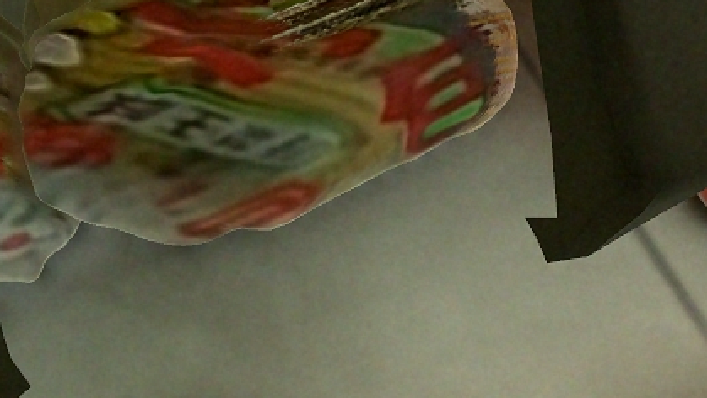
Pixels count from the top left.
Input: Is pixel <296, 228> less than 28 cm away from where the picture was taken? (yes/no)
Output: yes
